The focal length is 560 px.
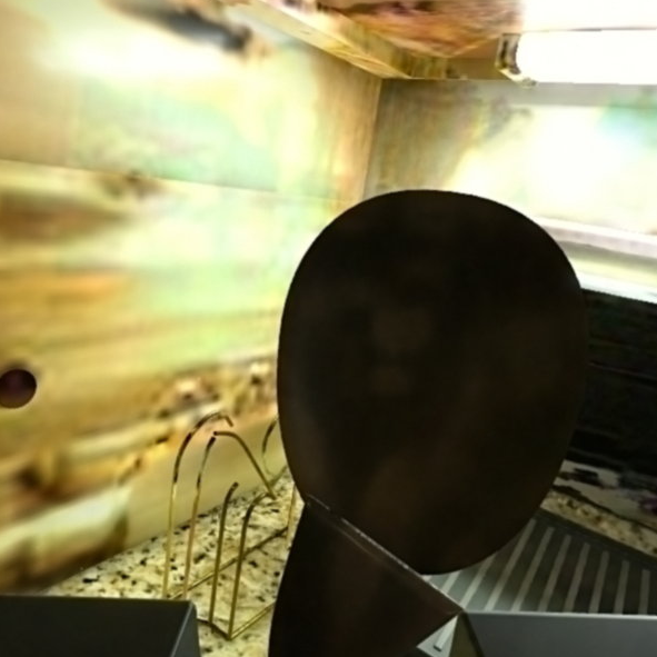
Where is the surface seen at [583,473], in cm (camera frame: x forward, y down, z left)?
(50.9, 13.0, -22.9)

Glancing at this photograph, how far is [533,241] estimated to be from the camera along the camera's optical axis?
0.120 meters

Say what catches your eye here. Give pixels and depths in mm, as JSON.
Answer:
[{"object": "dark brown serving spoon", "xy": [446, 345], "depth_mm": 139}, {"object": "wire rack", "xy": [172, 496], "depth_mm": 410}]

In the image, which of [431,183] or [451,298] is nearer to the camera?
[451,298]

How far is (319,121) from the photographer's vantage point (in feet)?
2.056

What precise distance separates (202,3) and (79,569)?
478mm

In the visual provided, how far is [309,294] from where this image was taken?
5.44 inches

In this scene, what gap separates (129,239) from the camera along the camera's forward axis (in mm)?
443

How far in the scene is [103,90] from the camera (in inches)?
16.52

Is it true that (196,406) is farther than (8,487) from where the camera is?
Yes

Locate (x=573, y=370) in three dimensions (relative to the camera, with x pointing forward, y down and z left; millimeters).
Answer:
(122, 9, -53)

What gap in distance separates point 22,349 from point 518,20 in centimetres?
47.8

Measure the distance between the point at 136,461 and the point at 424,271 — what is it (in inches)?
16.28

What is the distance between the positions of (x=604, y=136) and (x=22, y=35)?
0.518 meters

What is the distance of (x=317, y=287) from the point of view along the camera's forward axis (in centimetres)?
13.8

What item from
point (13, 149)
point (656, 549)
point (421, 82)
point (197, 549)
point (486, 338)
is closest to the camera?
point (486, 338)

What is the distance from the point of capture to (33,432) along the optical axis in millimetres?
403

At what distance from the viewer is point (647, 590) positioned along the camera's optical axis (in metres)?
0.413
